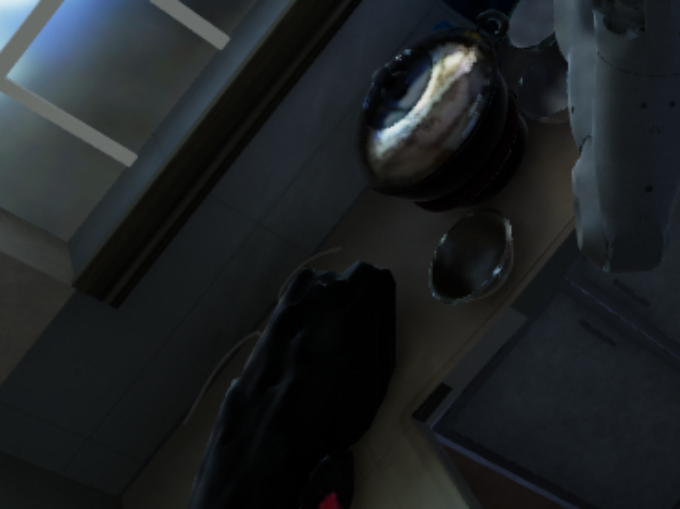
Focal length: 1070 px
[request] Estimate the camera's range to the small steel bowl at column 488, row 251.
[A] 1.24 m [B] 1.92 m
[reply] [B]
[request] Guess the length of the large steel domed lid at column 429, row 112.
[A] 0.16 m [B] 1.44 m [C] 0.34 m [D] 0.70 m
[reply] [C]
[request] Between the small steel bowl at column 488, row 251 and the dark bag at column 307, row 345, how far is it?
[A] 0.17 m [B] 0.37 m
[reply] [B]
